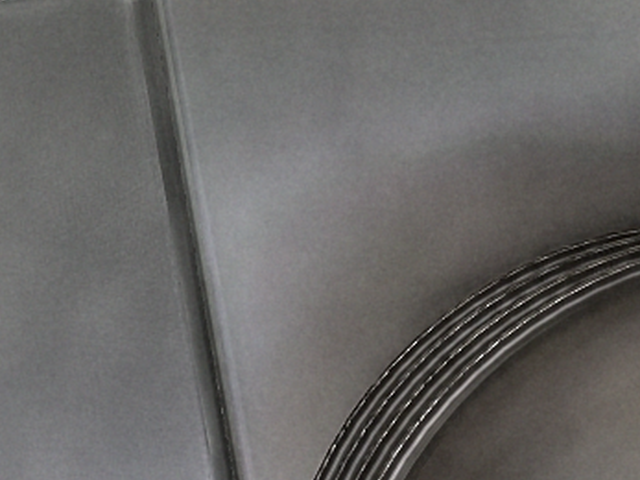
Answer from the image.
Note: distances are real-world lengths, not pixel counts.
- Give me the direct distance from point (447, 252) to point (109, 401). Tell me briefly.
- About 14.0 in.
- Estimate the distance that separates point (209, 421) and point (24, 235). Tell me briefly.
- ~4.7 in
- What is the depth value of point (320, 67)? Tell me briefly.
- Approximately 10.0 in.
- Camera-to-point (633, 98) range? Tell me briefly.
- The camera is 10.2 in from point (633, 98).
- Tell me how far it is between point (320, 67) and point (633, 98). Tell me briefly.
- roughly 2.5 in
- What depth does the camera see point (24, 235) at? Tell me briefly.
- The depth is 22.7 in.
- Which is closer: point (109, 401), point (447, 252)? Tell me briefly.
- Point (447, 252) is closest.
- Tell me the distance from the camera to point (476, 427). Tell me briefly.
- Its depth is about 8.6 in.
